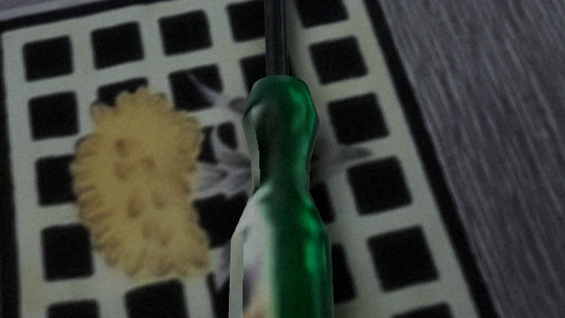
Is pixel column 317, row 267 less than 270 mm away from where the picture was taken?
Yes.
Give me the depth of pixel column 322, row 306.
About 108 mm.
Less than 150 mm from the camera: is that where pixel column 269, row 270 is?
Yes.
